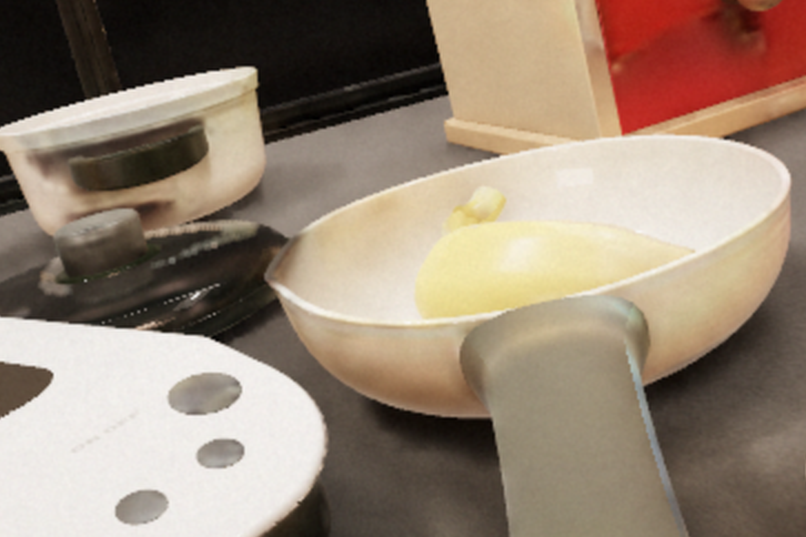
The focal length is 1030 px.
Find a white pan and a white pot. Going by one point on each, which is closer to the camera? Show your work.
White pan: at (580, 400), depth: about 12.7 cm
White pot: at (187, 136), depth: about 40.7 cm
Depths: 12.7 < 40.7
Closer to the camera: white pan
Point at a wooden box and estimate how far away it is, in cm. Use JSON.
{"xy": [562, 3], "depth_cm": 36.9}
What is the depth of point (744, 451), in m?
0.176
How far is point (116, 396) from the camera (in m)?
0.169
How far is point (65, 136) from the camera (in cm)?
41.2
